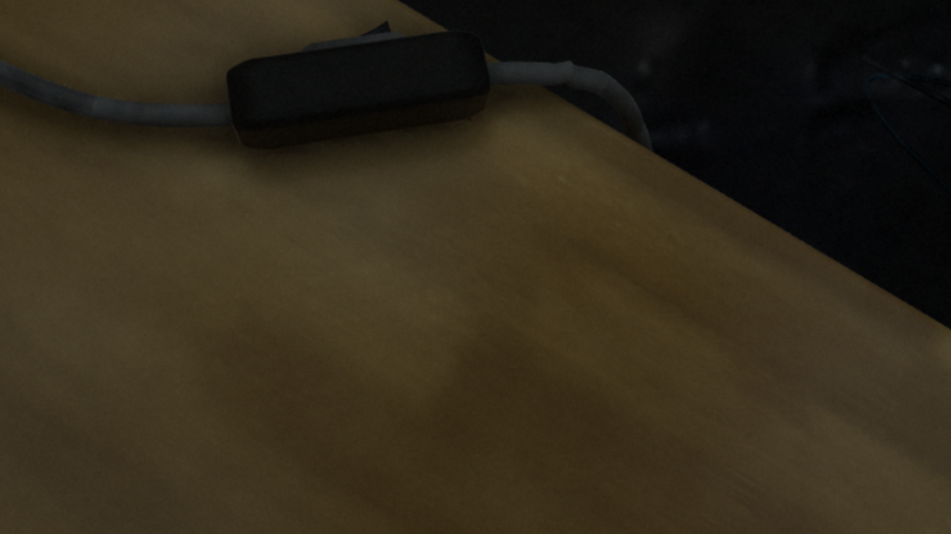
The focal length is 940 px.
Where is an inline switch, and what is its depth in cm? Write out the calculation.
Location: (407, 82)
Opposite edges: (228, 101), (485, 61)
Span in pixels = √((485 - 228)² + (101 - 61)²) = 260 px
Real span ≈ 6.3 cm
Distance = focal length × real span / span in pixels = 940 × 6.3 / 260 = 22.8 cm
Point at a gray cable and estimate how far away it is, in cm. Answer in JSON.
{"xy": [594, 83], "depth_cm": 25.0}
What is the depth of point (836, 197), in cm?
105.0
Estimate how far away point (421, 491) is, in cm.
22.3
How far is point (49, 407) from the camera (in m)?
0.22
